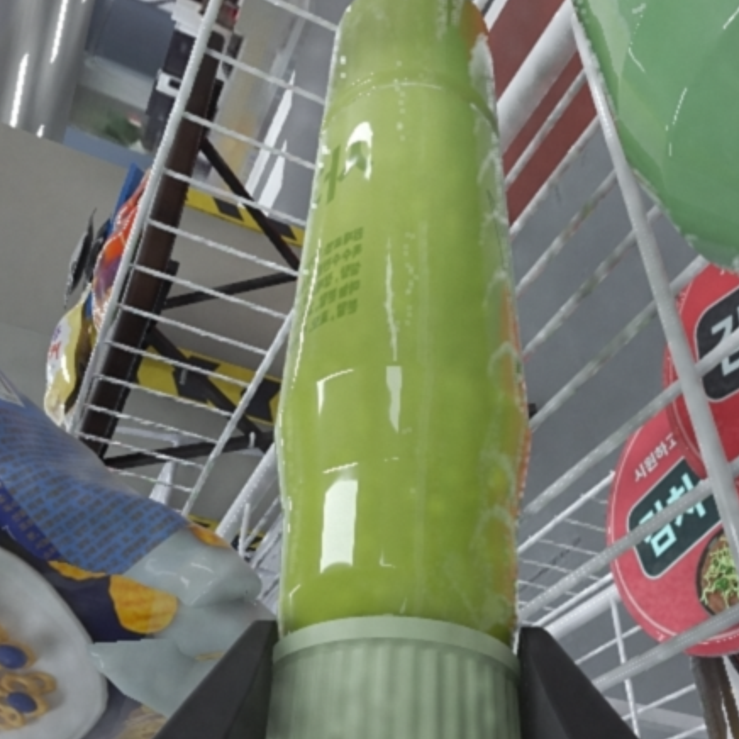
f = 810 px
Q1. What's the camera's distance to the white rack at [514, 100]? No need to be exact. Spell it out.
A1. Twenty-eight centimetres.

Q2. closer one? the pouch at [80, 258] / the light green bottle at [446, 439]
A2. The light green bottle.

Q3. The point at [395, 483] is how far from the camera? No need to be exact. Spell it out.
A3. Ten centimetres.

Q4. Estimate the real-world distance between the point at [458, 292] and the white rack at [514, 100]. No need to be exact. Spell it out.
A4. Eighteen centimetres.

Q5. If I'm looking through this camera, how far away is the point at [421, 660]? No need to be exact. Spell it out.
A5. Nine centimetres.

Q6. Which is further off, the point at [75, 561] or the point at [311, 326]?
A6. The point at [75, 561].

